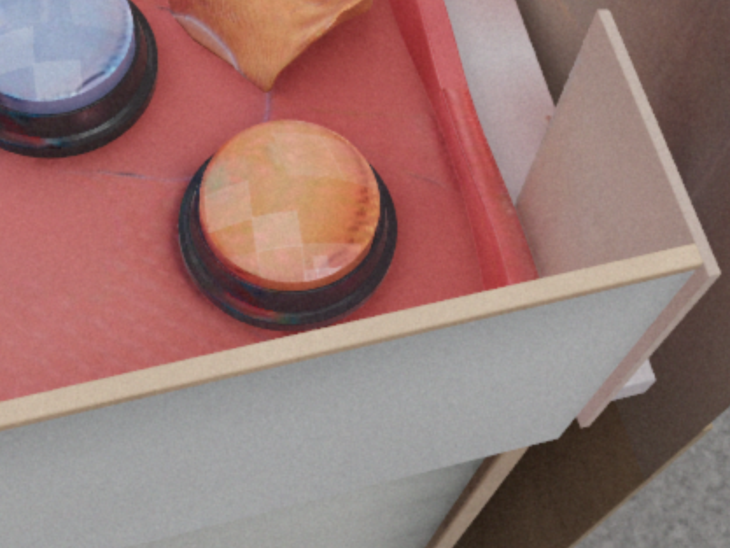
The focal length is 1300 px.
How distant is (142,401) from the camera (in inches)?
14.06

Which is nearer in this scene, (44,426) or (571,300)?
(44,426)

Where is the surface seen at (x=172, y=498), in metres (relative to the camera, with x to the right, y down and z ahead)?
(-0.068, 0.079, 0.460)

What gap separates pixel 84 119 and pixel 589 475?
0.333 m

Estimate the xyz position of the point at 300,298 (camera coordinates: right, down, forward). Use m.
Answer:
(-0.025, 0.009, 0.498)

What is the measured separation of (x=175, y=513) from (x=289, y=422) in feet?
0.300

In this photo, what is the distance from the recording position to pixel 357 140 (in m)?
0.552

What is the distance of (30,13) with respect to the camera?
20.38 inches

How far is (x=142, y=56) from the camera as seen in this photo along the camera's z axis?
53.8cm

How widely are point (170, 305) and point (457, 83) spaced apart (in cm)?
15.5

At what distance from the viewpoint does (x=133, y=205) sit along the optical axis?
529mm

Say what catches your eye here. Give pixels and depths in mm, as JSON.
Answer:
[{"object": "orange button", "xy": [263, 214], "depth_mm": 494}, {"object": "pale blue button", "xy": [55, 49], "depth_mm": 513}]

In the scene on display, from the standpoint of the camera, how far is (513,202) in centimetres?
55.5

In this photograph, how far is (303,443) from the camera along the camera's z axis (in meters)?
0.443

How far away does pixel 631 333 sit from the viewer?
431 mm

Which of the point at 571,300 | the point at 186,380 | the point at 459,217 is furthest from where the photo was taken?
the point at 459,217

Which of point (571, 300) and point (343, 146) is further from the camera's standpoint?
point (343, 146)
